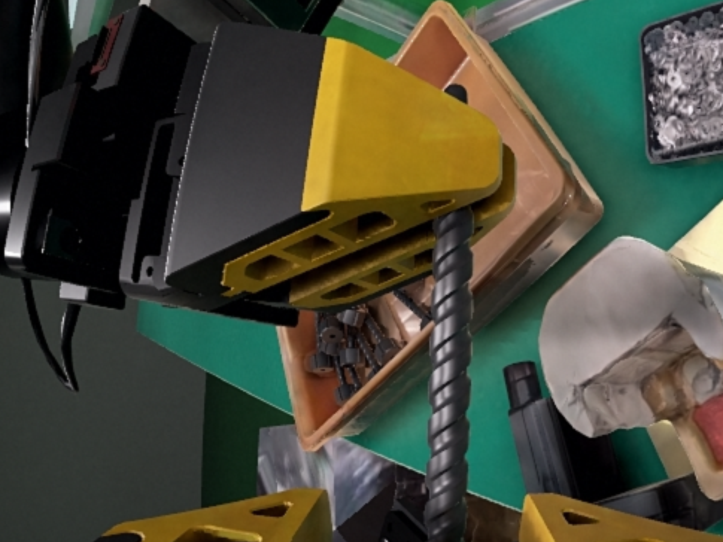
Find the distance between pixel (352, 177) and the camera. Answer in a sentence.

In this image, the depth of pixel (352, 177) is roughly 93 mm.

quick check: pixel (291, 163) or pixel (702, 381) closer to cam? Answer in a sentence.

Out of pixel (291, 163) and pixel (702, 381), closest to the camera is pixel (291, 163).

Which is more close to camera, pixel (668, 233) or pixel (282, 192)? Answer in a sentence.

In the depth comparison of pixel (668, 233) and pixel (282, 192), the closer one is pixel (282, 192).

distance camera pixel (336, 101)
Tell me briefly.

The image puts pixel (336, 101) at a depth of 95 mm.

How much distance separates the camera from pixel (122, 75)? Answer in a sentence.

From where the picture was taken, pixel (122, 75) is about 111 mm away.

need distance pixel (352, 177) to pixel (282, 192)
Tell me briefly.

The distance of pixel (352, 177) from pixel (282, 192) is about 13 mm.

